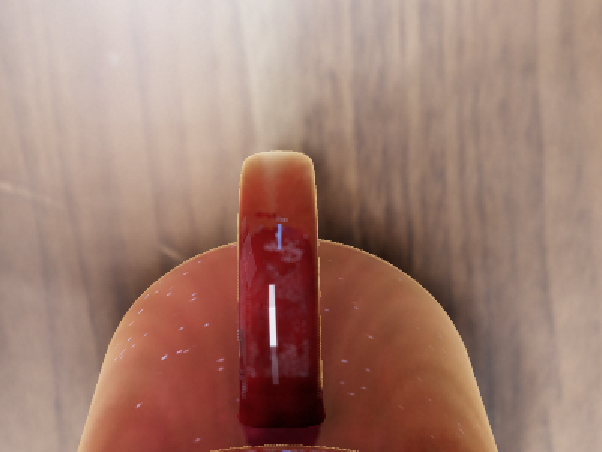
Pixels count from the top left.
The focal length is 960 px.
camera-to-surface at [370, 295] distance:
18.1 cm
the surface at [374, 310] camera distance:
17.7 cm
the surface at [210, 194] distance from the surface at [164, 50]:
3.2 cm
d(the surface at [132, 165], the surface at [258, 81]):
3.1 cm
estimated depth of the surface at [132, 165]:
19.5 cm
Euclidean distance the surface at [370, 295] to the surface at [374, 310]:
0.5 cm
